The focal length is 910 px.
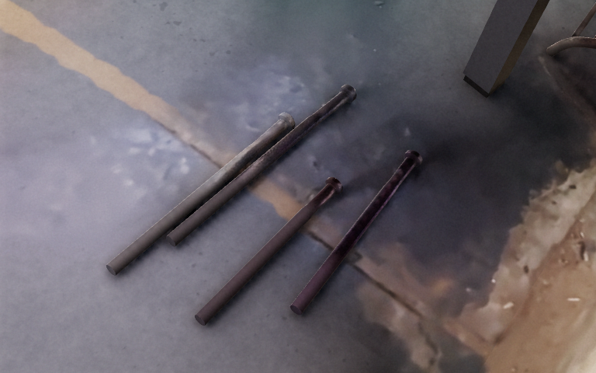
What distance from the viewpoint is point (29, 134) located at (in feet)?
3.277

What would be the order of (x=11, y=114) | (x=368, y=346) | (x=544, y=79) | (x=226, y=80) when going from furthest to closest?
(x=544, y=79) > (x=226, y=80) > (x=11, y=114) > (x=368, y=346)

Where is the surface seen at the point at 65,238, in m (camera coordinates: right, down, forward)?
(-0.240, 0.054, 0.936)

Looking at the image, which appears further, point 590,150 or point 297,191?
point 590,150

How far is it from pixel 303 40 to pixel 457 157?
0.243 m

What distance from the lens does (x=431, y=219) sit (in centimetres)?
101.9

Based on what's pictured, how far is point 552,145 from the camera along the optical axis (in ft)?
3.625

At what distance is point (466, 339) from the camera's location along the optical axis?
0.944m

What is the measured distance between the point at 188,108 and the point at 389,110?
9.55 inches

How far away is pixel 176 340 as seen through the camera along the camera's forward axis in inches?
35.21

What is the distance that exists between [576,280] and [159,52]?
55.0cm

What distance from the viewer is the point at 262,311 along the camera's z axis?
92.5cm

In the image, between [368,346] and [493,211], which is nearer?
[368,346]

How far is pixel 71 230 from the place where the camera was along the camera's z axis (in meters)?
0.942

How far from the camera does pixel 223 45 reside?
111.2 centimetres

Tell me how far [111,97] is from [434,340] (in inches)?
17.87

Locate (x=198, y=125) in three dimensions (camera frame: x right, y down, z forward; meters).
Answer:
(-0.114, -0.070, 1.040)
